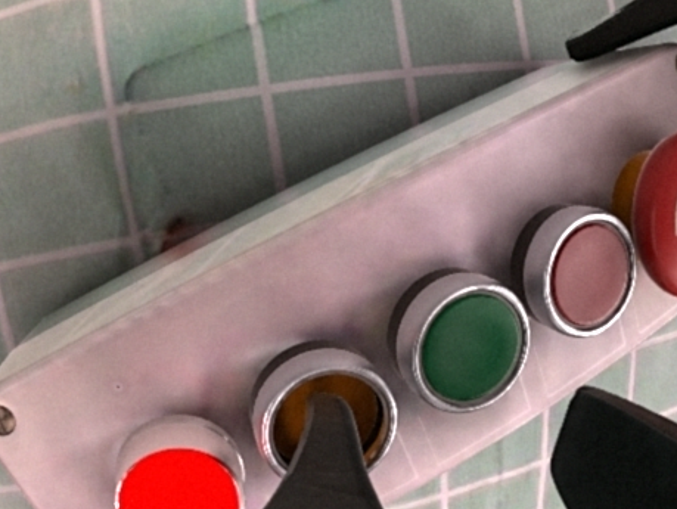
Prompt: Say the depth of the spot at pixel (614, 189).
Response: 12.6 cm.

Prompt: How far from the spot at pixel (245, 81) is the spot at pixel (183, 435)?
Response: 10.4 cm.

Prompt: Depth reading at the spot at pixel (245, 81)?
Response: 16.2 cm.

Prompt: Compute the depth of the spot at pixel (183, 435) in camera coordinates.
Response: 10.0 cm.

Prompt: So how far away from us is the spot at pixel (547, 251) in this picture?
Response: 11.0 cm.

